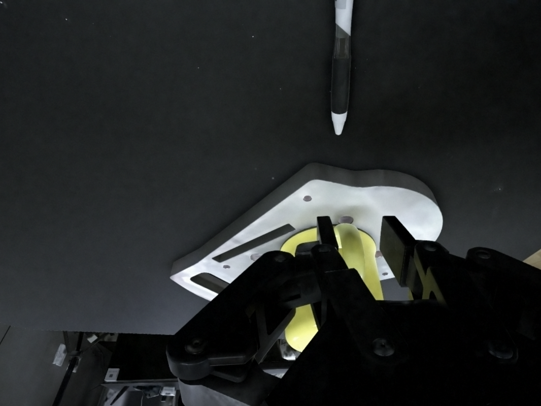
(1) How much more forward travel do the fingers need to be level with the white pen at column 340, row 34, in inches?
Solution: 1.0 in
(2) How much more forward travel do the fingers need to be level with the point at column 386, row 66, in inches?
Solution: 1.8 in
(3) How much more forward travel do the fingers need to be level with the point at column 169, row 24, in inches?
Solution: 1.2 in
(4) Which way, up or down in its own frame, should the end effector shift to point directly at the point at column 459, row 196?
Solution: down
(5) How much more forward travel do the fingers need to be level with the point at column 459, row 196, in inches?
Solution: 4.2 in
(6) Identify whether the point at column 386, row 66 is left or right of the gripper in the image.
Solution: right
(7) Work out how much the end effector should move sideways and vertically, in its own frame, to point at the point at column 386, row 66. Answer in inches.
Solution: right: 0.9 in / up: 3.5 in
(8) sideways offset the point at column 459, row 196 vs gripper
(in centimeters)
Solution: right: 11.6 cm
